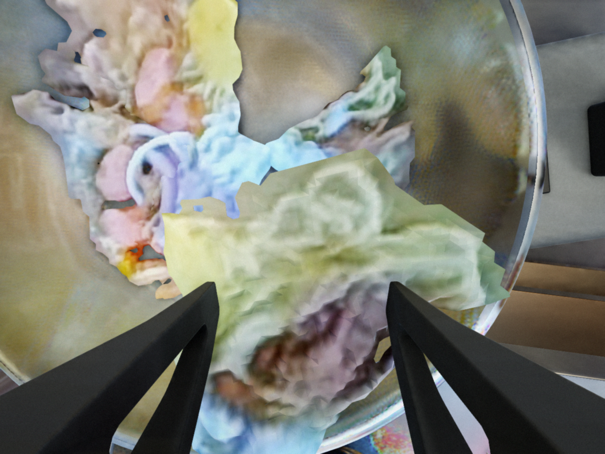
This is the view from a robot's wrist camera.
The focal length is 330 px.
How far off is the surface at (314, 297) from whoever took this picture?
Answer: Roughly 0.111 m.
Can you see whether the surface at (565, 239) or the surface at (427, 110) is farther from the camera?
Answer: The surface at (565, 239).
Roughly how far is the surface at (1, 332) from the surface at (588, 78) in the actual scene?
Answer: Roughly 1.047 m.
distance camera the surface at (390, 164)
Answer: Roughly 0.220 m.
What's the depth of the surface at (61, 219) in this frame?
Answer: Roughly 0.238 m.
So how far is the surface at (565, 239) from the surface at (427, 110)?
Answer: Roughly 0.807 m.
